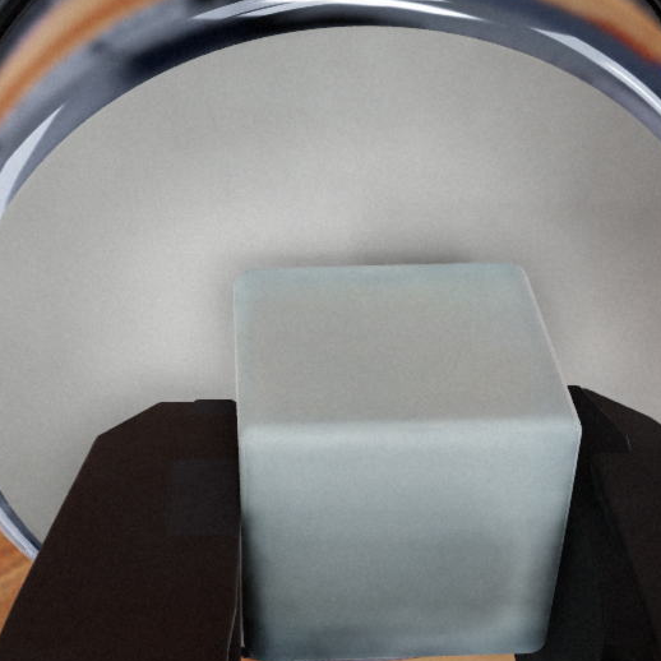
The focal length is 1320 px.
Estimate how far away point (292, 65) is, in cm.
11.5
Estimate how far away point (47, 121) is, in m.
0.119
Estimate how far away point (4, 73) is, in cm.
12.7
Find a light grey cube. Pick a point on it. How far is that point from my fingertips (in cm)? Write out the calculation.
Where the fingertips would meet: pixel (375, 479), depth ≈ 11.9 cm
Light grey cube: pixel (454, 414), depth ≈ 9.4 cm
Forward = object depth - fingertip depth = 9.4 - 11.9 = -2.5 cm
Right of the fingertips ≈ 0.3 cm
Down from the fingertips ≈ -0.7 cm
Total distance = sqrt(forward^2 + right^2 + down^2) = sqrt((-2.5)^2 + 0.3^2 + (-0.7)^2) = 2.6 cm
